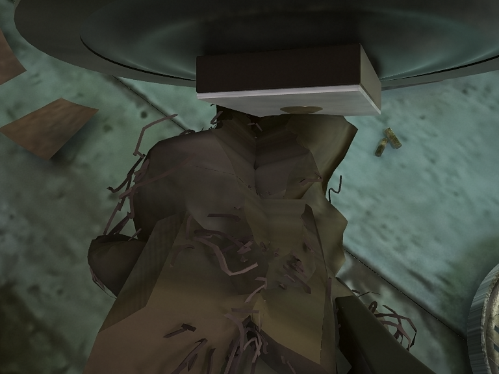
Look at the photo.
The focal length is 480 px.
jaw tips to the brown abrasive strip at <41, 134> forward along the approach axis:
0.195 m
gripper lateral delta to the brown abrasive strip at <41, 134>:
left 0.141 m
